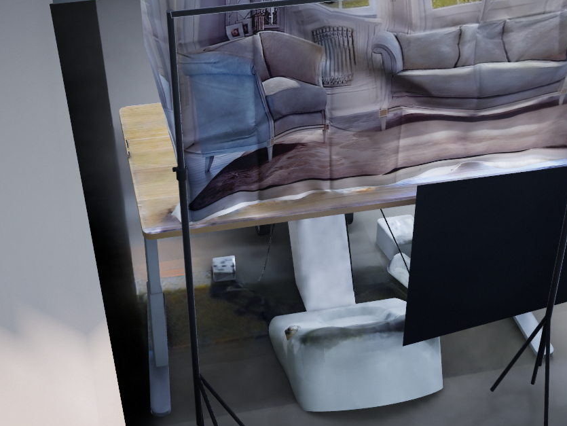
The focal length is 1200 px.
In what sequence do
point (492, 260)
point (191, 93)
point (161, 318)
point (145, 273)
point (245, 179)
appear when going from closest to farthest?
point (191, 93), point (245, 179), point (492, 260), point (161, 318), point (145, 273)

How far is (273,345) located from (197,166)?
1.135m

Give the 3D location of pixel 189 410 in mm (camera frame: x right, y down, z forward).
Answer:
(-338, 710, 4293)

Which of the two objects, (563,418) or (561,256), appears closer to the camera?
(561,256)

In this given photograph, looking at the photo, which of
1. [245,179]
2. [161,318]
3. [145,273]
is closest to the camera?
[245,179]

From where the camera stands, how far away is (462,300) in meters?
4.105

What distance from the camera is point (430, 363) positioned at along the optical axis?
4.308 metres

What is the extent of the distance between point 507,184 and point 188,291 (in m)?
1.073

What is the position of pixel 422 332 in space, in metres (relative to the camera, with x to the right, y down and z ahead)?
(0.482, 0.416, 4.156)

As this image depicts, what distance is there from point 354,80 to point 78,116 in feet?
8.250

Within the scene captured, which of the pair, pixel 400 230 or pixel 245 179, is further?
pixel 400 230

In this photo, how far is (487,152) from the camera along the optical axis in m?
3.966

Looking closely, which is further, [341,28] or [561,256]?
[561,256]

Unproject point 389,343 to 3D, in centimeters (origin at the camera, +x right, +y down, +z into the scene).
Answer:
(37.4, 46.0, 421.2)

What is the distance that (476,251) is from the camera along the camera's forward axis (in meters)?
3.982

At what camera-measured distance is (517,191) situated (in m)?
3.862

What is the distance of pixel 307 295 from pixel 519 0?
158.7 centimetres

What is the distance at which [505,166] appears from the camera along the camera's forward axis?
400.1 centimetres

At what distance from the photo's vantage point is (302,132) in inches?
147.39

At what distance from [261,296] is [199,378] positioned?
35.37 inches

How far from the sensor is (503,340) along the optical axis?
15.072ft

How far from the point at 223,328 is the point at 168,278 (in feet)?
1.244

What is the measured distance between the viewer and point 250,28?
11.361 feet
